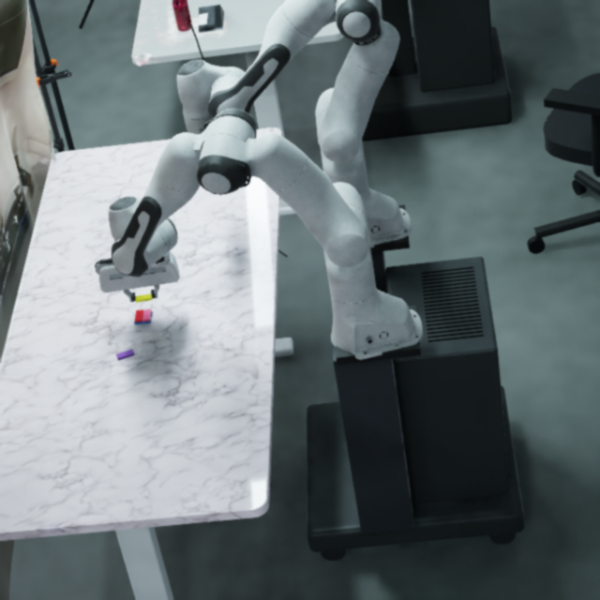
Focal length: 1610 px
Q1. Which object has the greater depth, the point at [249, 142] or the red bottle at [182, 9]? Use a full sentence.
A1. Between the point at [249, 142] and the red bottle at [182, 9], the object deeper in the scene is the red bottle at [182, 9].

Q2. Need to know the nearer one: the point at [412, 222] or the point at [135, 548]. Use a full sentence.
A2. Of the point at [412, 222] and the point at [135, 548], the shallower in depth is the point at [135, 548].

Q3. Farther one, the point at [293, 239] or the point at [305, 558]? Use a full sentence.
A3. Measured from the camera, the farther of the point at [293, 239] and the point at [305, 558] is the point at [293, 239].

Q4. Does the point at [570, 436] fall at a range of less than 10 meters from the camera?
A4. Yes

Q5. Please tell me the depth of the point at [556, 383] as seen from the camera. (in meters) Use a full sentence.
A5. The photo places the point at [556, 383] at a depth of 4.83 meters.

